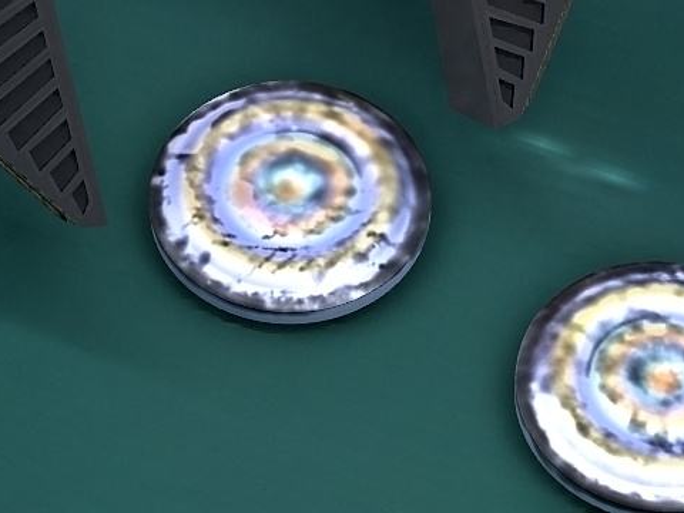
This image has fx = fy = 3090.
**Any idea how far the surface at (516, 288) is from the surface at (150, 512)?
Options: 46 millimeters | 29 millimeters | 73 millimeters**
73 millimeters

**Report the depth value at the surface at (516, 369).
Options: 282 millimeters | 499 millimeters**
499 millimeters

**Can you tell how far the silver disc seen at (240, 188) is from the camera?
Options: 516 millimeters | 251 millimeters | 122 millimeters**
516 millimeters

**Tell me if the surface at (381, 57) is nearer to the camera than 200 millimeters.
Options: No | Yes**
No

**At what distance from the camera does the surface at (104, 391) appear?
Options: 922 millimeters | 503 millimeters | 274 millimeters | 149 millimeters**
503 millimeters

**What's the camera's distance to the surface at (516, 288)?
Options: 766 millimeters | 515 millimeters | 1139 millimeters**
515 millimeters

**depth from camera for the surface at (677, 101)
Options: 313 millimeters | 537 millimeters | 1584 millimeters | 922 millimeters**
537 millimeters

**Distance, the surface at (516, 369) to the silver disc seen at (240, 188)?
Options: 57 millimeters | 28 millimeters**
57 millimeters

